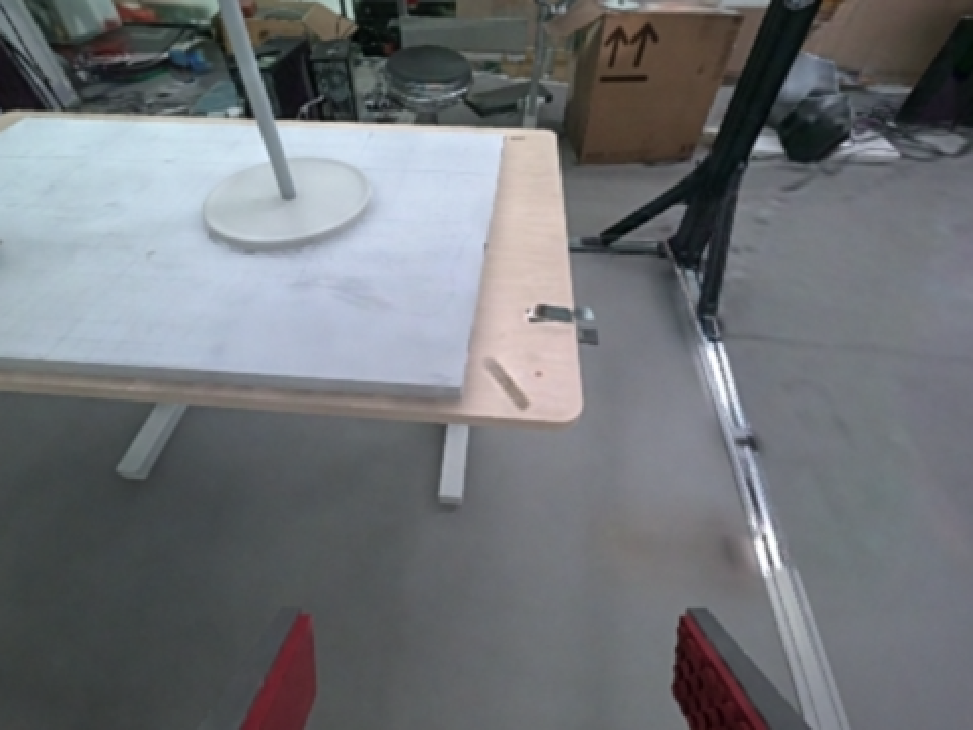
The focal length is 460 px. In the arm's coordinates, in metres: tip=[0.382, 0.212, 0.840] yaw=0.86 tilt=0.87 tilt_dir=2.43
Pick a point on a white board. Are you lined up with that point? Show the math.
White board: at (404, 313)
Going straight down, the gripper lands at: (468, 728)
Error right in the image ≈ -0.067 m
Error up in the image ≈ 0.308 m
Image right, in the arm's axes = (cos(yaw), sin(yaw)) = (cos(0.86), sin(0.86)) = (0.652, 0.758)
Image up, in the arm's axes = (-sin(yaw), cos(yaw)) = (-0.758, 0.652)
Move = error right × image right + error up × image up = -0.067 × (0.652, 0.758) + 0.308 × (-0.758, 0.652) = (-0.277, 0.150) m
Target = tip + move = (0.382, 0.212) + (-0.277, 0.150) = (0.105, 0.362) m
Distance to move = √((-0.277)² + 0.150²) = 0.315 m
Lined up (within 0.02 m)? 0.315 ≥ 0.02, so no
